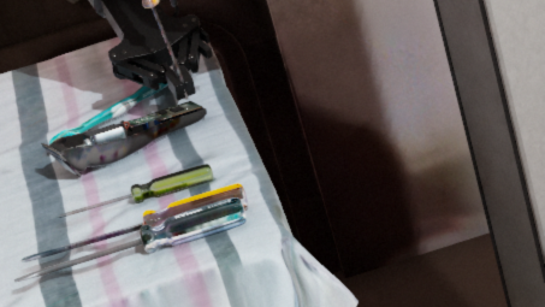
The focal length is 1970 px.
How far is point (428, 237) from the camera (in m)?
2.913
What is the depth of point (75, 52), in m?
2.011
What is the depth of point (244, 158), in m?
1.633
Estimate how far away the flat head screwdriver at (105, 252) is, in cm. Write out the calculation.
Actual size ≈ 18.4 cm
Opposite edges: (14, 281), (244, 209)
Apparent size = sqrt((244 - 14)^2 + (281 - 209)^2) = 241 px
Distance from the camera = focal length * actual size / apparent size = 1970 * 18.4 / 241 = 150.4 cm
